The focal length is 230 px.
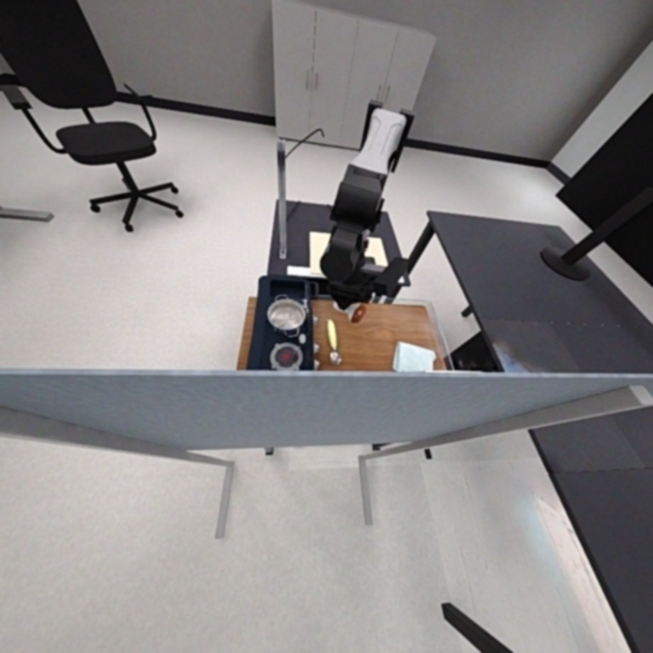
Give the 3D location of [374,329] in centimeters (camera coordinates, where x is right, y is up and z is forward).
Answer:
(15.1, -0.9, 72.4)

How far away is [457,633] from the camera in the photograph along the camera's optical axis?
2.834 ft

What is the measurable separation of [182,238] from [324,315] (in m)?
1.64

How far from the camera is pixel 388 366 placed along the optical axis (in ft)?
2.17

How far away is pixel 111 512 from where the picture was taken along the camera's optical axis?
90.9 cm

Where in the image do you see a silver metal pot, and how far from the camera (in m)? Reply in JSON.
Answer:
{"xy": [278, 312], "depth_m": 0.646}

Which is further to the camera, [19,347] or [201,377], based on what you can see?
[19,347]

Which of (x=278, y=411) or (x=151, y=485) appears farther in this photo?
(x=151, y=485)

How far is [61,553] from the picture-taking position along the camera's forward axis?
0.83 m

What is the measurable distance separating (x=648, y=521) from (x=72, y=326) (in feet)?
7.47

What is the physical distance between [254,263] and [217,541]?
1.56m

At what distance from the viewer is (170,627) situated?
2.556ft

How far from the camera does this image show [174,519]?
923mm

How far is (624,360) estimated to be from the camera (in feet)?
2.41

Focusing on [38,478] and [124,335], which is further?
[124,335]

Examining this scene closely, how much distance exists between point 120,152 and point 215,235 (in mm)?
669

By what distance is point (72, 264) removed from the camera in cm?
150.7

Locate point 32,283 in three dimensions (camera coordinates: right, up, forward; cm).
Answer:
(-177.0, 25.9, 139.2)
